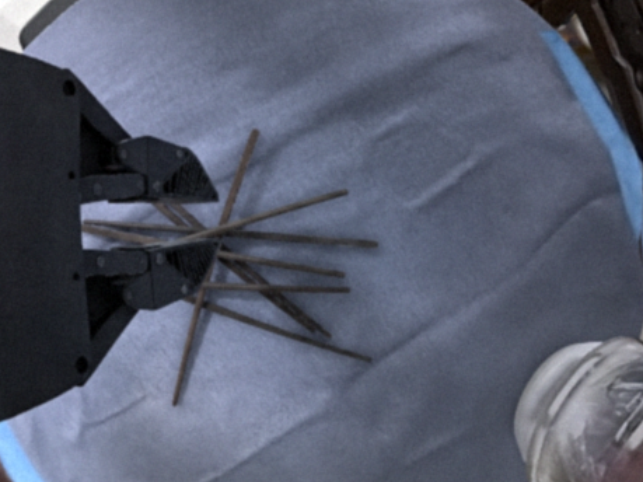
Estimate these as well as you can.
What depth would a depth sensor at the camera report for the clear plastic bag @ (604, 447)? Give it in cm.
approximately 17.9 centimetres
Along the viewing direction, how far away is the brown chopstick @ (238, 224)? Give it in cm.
approximately 25.1 centimetres
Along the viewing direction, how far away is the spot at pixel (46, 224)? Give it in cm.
approximately 6.2 centimetres
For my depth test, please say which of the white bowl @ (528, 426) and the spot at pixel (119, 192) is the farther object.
the white bowl @ (528, 426)
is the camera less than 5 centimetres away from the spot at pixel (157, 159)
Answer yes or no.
no
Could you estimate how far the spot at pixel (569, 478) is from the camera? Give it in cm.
approximately 19.6 centimetres
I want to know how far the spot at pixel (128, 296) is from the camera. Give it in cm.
approximately 11.0 centimetres
